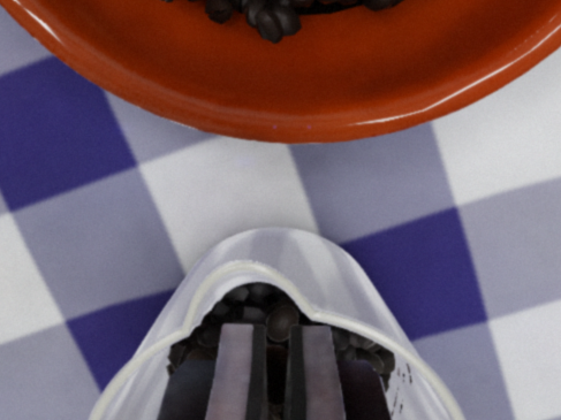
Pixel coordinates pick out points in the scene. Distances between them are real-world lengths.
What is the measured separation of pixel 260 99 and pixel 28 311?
11.9cm

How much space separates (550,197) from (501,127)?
27 mm

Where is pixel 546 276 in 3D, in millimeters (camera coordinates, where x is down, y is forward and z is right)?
(21, 224, 84)

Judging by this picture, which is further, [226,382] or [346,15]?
[346,15]

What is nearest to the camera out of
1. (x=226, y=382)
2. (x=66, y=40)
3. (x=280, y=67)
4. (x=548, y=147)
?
(x=226, y=382)

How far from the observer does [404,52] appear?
6.80 inches

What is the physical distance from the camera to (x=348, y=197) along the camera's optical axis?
218 mm

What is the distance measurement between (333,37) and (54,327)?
0.421 feet

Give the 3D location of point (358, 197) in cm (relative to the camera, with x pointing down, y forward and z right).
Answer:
(-0.4, 21.8, 2.4)

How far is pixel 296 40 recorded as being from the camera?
0.19 m

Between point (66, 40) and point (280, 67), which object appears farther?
point (280, 67)

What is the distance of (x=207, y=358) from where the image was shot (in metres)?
0.19

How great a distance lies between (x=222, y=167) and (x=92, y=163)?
1.55 inches

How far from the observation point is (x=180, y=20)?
181mm

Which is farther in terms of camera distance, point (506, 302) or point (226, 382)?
point (506, 302)

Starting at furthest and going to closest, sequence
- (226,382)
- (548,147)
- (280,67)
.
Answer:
(548,147)
(280,67)
(226,382)

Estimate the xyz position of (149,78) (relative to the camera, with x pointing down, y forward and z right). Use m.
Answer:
(-0.028, 0.154, -0.028)

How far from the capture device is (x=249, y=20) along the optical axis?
185mm

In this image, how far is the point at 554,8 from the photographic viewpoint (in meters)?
0.15

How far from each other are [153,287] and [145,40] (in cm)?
8.8

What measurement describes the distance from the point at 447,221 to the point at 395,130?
0.237 ft

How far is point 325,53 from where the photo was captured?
0.596ft

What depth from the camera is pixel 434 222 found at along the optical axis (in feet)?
0.72
